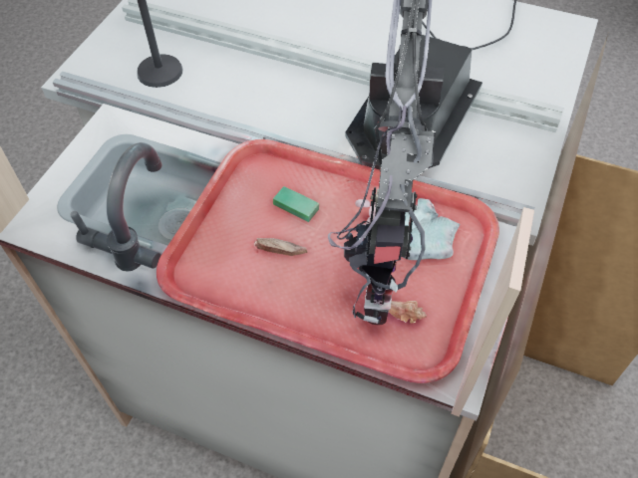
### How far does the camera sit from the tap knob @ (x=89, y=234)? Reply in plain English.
I'd estimate 947 millimetres.

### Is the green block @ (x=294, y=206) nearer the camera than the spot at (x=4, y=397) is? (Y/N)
Y

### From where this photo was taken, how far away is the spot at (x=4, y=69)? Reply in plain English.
Roughly 2311 millimetres.

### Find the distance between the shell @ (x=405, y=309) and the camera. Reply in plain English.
864 millimetres.

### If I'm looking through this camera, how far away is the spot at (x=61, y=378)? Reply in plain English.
Maybe 1654 millimetres.

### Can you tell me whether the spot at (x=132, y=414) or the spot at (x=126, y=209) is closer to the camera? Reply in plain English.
The spot at (x=126, y=209), it seems.

